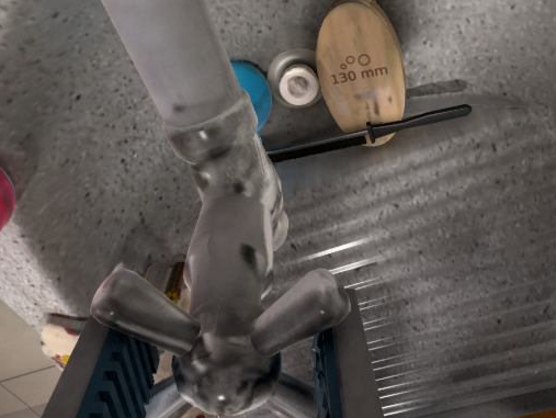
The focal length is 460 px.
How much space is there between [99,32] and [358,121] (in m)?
0.221

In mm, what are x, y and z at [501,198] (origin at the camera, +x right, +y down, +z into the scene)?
(192, -9, 391)

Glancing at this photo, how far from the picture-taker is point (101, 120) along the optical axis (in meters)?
0.367

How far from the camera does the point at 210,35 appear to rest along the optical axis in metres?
0.114

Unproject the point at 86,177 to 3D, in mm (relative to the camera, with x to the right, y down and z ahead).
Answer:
(-155, -26, 368)

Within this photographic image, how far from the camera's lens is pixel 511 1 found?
33.4cm

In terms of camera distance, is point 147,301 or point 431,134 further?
point 431,134

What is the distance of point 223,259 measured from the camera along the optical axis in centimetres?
11.4

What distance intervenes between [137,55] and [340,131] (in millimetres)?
367

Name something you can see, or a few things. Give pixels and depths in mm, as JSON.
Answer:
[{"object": "white sink plug", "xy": [307, 83], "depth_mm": 417}, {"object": "wooden scrub brush", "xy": [367, 81], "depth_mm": 380}]

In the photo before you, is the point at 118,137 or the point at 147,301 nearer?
the point at 147,301

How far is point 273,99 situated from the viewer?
0.444 m

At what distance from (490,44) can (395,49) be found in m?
0.083

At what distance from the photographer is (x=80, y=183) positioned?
1.190 ft

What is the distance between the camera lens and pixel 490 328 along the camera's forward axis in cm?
40.7

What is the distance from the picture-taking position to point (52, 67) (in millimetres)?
295

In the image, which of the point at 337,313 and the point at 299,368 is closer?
the point at 337,313

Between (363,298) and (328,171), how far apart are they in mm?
124
